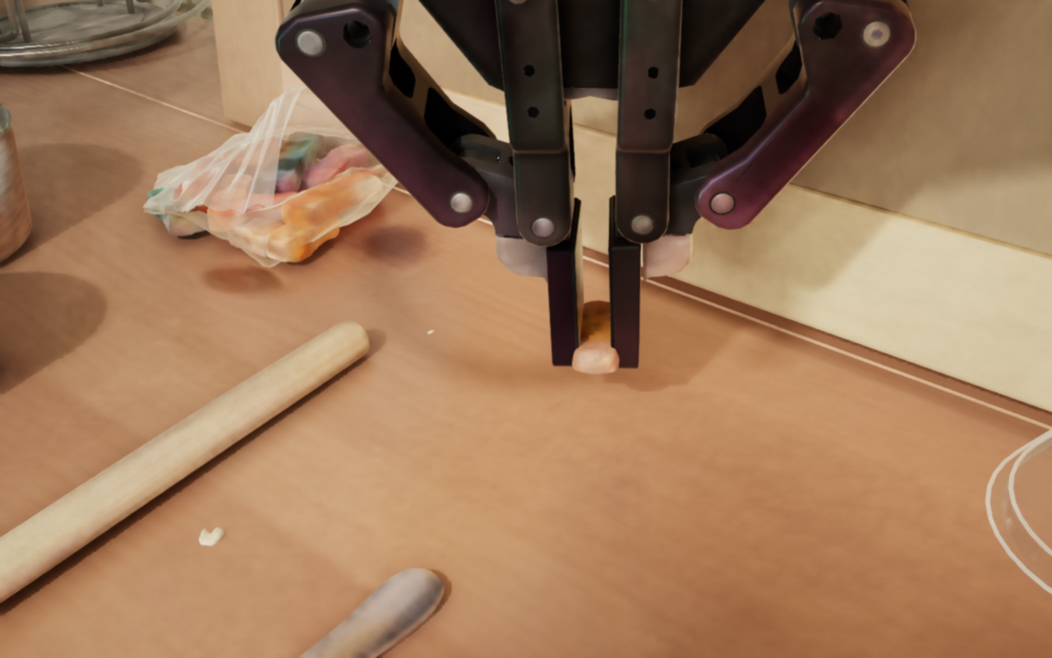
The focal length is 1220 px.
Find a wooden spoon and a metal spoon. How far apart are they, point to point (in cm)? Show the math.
Wooden spoon: pixel (81, 509), depth: about 27.4 cm
Metal spoon: pixel (374, 633), depth: about 24.9 cm
Difference across the image: about 7.2 cm
Depth difference = 27.4 - 24.9 = 2.5 cm
Straight-line distance = sqrt(difference across the image^2 + depth difference^2) = sqrt(7.2^2 + 2.5^2) = 7.6 cm
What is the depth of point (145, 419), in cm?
32.4
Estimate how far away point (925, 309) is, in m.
0.32
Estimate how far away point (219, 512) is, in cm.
28.9
